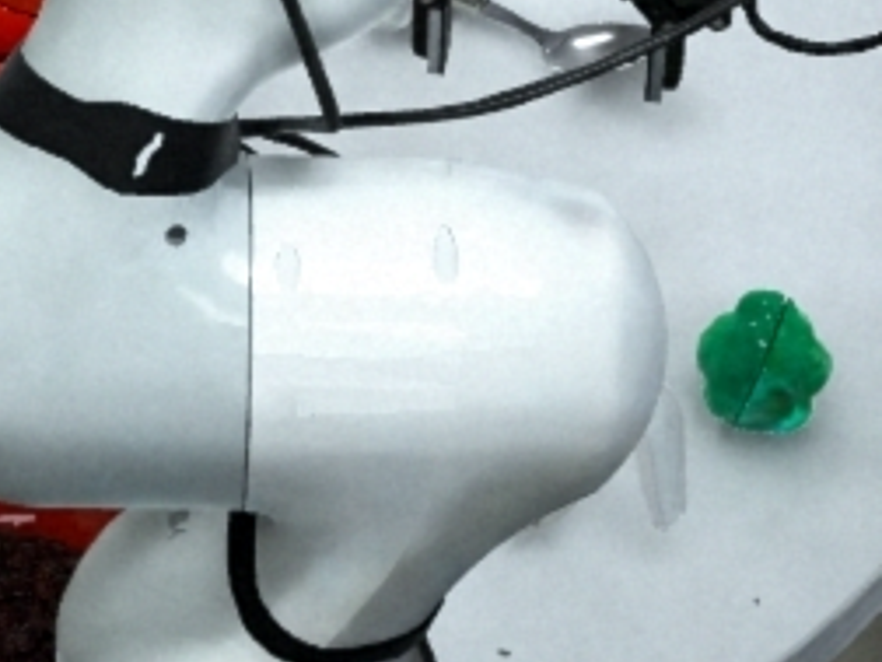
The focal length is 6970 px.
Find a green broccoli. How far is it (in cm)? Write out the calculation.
Location: (740, 348)
Endpoints: (707, 404), (755, 291)
Apparent size = √((755 - 707)² + (404 - 291)²) = 123 px
Physical size ≈ 5.0 cm
Depth = focal length · physical size / apparent size = 6970 · 5.0 / 123 = 283.3 cm
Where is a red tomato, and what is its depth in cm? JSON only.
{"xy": [12, 26], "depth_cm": 294.6}
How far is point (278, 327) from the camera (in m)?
2.088
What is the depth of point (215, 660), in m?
2.167
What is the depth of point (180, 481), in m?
2.110
